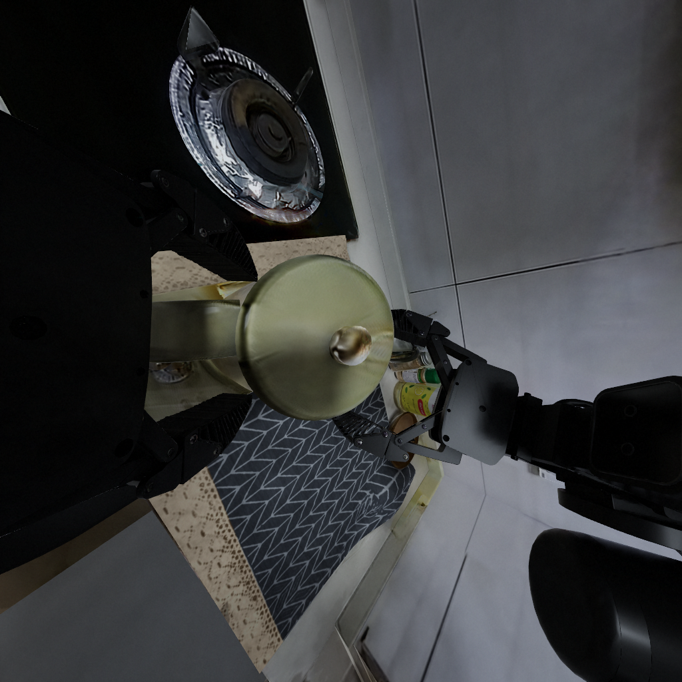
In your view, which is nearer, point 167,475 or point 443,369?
point 167,475

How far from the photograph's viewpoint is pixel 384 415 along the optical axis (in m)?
0.527

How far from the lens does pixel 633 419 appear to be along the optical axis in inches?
3.81

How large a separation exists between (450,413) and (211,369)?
0.268 meters

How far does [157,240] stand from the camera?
3.32 inches

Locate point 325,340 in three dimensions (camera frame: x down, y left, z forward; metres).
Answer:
(-0.001, 0.011, 0.151)

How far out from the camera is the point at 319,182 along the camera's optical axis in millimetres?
384

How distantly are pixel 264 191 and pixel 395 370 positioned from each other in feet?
1.491

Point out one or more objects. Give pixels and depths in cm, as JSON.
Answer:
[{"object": "silver foil burner liner", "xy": [243, 188], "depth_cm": 30.4}, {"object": "pale green kettle", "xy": [299, 331], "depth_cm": 14.0}]

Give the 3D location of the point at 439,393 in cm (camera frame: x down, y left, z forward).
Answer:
(5.7, -10.6, 22.6)

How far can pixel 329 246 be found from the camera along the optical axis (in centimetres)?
40.7

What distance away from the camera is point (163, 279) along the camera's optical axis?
252 millimetres

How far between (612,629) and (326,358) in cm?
22.6

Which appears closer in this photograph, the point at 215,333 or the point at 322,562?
the point at 215,333

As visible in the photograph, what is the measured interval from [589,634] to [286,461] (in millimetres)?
337

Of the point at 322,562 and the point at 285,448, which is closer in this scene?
the point at 285,448

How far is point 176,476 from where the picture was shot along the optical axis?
99 mm

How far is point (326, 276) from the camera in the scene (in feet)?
0.498
